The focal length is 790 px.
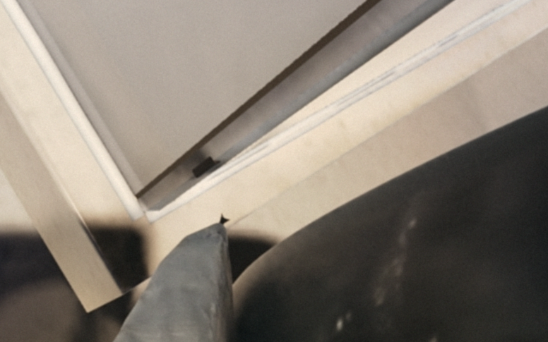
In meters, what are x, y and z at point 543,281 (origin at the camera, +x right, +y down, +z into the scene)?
(0.023, 0.009, 0.067)

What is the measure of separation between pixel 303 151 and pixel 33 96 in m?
0.084

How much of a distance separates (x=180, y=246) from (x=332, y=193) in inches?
7.42

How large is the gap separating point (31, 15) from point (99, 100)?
3.3cm

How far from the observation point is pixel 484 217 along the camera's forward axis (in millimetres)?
76

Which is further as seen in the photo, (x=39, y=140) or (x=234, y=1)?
(x=39, y=140)

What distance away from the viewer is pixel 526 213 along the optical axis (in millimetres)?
72

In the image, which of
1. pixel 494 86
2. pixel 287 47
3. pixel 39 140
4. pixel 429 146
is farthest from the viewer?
pixel 494 86

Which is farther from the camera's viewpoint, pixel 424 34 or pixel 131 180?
pixel 131 180

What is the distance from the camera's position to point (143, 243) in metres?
0.216

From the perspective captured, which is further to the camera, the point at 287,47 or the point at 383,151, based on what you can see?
the point at 383,151

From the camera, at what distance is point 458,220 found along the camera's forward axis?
8.0cm

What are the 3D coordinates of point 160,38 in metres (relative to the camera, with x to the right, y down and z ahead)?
(-0.024, -0.029, 0.170)

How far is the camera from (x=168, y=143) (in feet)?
0.621

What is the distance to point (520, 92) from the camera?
1.186 feet

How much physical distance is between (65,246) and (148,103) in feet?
0.212

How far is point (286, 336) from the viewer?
99 mm

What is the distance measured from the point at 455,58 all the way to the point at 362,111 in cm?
5.0

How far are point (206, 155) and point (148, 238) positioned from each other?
0.162 feet

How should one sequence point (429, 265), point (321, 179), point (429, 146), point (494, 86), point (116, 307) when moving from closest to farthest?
point (429, 265) < point (116, 307) < point (321, 179) < point (429, 146) < point (494, 86)

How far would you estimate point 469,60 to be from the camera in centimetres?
29.5

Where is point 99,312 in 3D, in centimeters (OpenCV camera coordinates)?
(-5.5, 4.5, 24.5)

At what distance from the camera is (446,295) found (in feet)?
0.249
